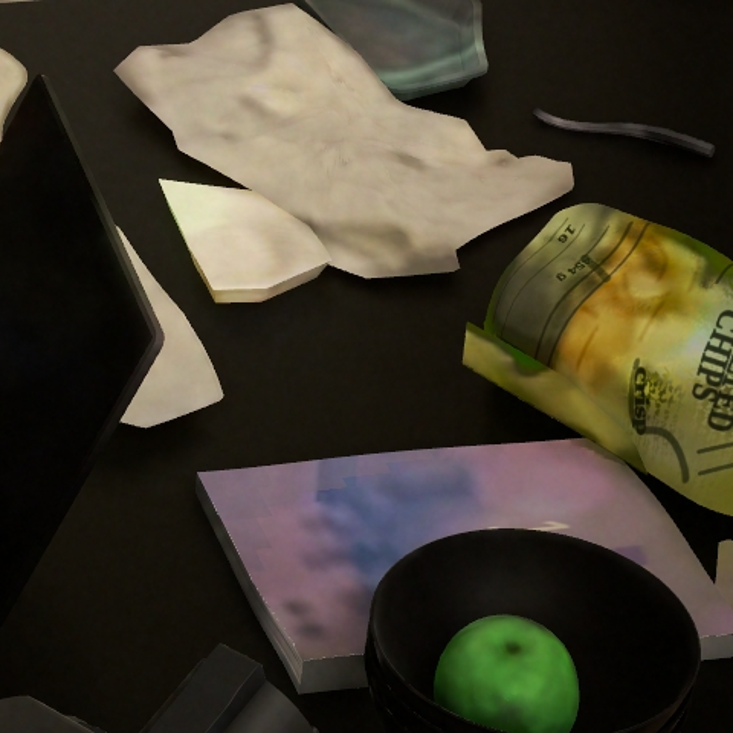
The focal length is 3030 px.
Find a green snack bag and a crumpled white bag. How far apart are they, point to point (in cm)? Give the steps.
Green snack bag: at (600, 344), depth ~ 190.7 cm
Crumpled white bag: at (283, 116), depth ~ 225.6 cm
Gap in the image plane ~ 25.2 cm
Depth gap = 225.6 - 190.7 = 34.9 cm
Total distance = sqrt(gap in the image plane**2 + depth gap**2) = sqrt(25.2**2 + 34.9**2) = 43.0 cm
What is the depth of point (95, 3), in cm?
247.1
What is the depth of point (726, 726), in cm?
168.4
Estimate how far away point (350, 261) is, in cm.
209.9
